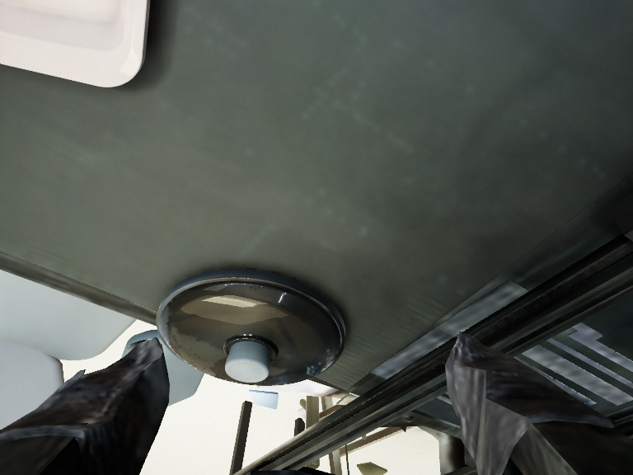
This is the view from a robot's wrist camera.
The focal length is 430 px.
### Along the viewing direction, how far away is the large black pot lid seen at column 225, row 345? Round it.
about 10 in

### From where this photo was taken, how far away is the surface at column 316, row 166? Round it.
about 8 in

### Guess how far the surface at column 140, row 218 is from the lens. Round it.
about 9 in

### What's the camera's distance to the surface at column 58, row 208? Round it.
about 9 in

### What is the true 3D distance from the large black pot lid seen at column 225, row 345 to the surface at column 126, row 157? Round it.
about 5 in

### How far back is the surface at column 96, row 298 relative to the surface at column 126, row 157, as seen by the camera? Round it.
about 3 in

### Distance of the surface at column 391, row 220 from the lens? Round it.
about 8 in

